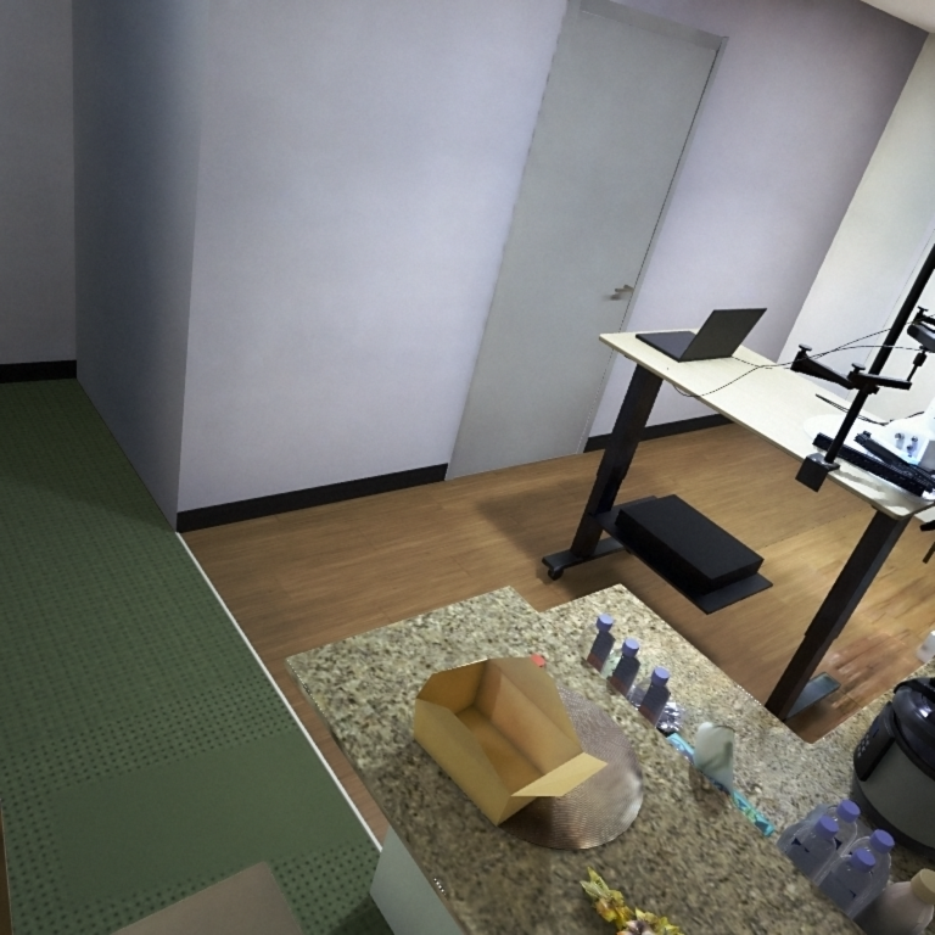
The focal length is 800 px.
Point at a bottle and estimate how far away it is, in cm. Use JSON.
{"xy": [643, 698], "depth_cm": 148.2}
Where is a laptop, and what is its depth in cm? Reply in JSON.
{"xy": [678, 345], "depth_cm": 297.1}
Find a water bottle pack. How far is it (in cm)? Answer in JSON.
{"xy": [818, 834], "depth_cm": 126.0}
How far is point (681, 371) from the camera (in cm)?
276.7
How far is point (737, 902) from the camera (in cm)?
118.4
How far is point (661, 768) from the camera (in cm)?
137.3
